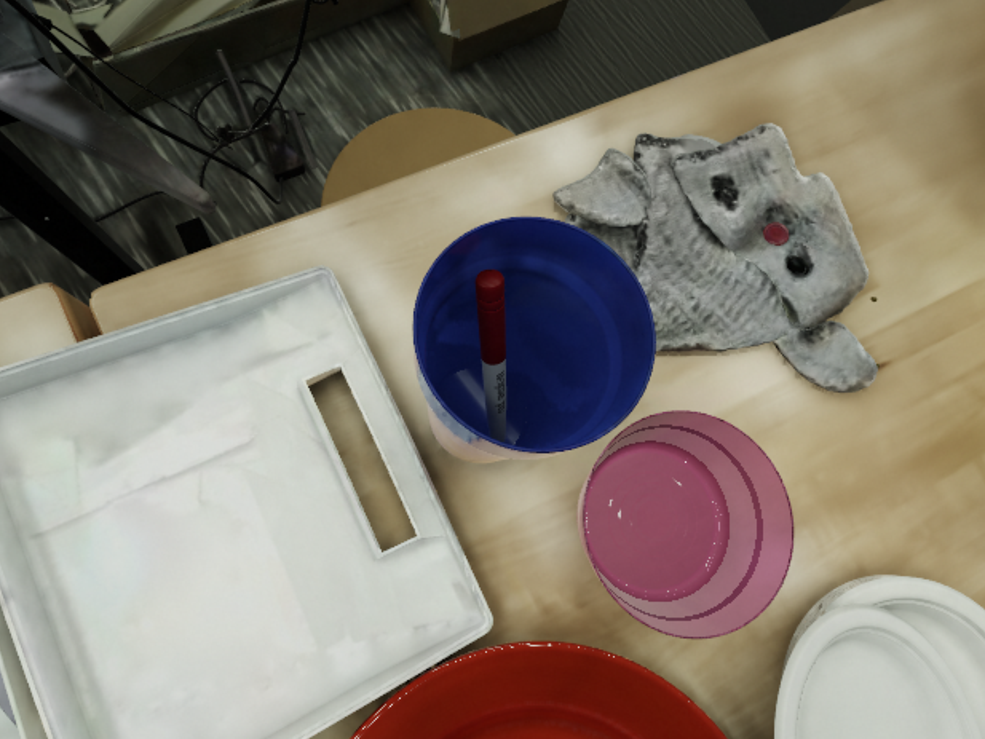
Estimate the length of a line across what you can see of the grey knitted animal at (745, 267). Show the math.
Real size ≈ 21.8 cm
Edges: (650, 134), (834, 392)
Size in the image = √((834 - 650)² + (392 - 134)²) = 317 px
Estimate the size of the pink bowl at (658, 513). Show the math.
Real size ≈ 12.1 cm
Edges: (635, 421), (739, 628)
Size in the image = √((739 - 635)² + (628 - 421)²) = 232 px
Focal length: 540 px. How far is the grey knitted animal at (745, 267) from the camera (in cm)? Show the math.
Distance = focal length × real size / size in the image = 540 × 21.8 / 317 = 37.1 cm
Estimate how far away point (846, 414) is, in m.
0.363
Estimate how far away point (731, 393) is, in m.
0.357
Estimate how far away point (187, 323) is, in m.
0.308
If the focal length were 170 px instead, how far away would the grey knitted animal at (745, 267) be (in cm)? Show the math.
Distance = focal length × real size / size in the image = 170 × 21.8 / 317 = 11.7 cm
